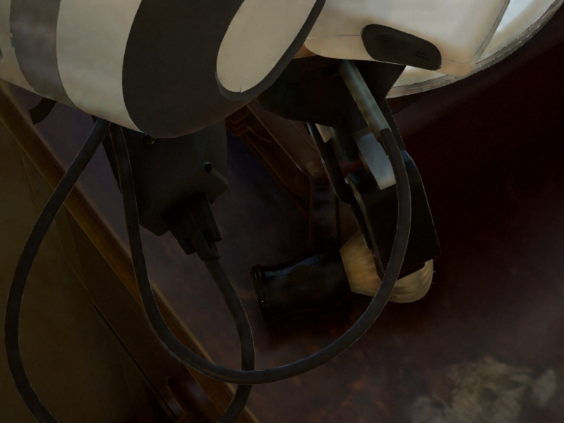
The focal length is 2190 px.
Judging by eye, the brush at (297,292) is 1.3 meters from the camera.
Measured point to point, pixel (449,330) and the brush at (297,292) are 0.1 meters apart.
From the camera's viewpoint, the farther of pixel (286,44) and pixel (297,414) is pixel (297,414).
Seen from the camera, of pixel (71,237) and pixel (449,330) the further one is pixel (71,237).
Seen from the camera, pixel (250,39) lies at a depth of 0.7 meters.
Measured from the camera, pixel (133,273) is 1.3 meters away.
The real-world distance between pixel (515,341) and pixel (250,39) is approximately 0.6 meters.
A string stretched from pixel (286,44) to pixel (297,414) would measure 0.5 meters.
